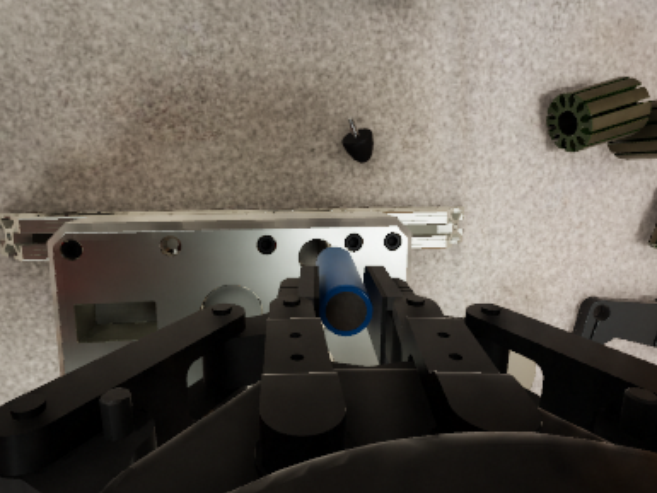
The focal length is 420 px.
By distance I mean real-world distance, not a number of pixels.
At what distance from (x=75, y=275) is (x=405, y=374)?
177 mm

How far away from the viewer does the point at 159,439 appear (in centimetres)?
8.6

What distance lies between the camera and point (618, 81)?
0.892ft

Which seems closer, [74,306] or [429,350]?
[429,350]

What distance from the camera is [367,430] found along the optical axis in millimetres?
66

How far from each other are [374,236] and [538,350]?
0.424 feet

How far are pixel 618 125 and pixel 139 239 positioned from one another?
0.291m

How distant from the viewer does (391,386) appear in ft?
0.258

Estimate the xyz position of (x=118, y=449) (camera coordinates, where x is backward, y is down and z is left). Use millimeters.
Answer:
(-70, 34, 36)

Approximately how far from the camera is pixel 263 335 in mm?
108

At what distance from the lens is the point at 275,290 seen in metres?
0.214

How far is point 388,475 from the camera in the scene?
24 mm

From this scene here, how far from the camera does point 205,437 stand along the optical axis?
64 mm

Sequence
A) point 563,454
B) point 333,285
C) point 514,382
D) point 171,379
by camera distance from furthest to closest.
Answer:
point 333,285
point 171,379
point 514,382
point 563,454

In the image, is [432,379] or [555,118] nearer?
[432,379]

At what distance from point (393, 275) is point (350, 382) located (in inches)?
5.86

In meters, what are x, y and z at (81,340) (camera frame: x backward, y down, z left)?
(-0.203, 0.046, 0.124)

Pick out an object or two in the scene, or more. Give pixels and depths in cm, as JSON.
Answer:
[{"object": "small black knob", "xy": [360, 142], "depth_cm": 25.3}, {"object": "dark grey bracket", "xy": [649, 321], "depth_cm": 32.3}]
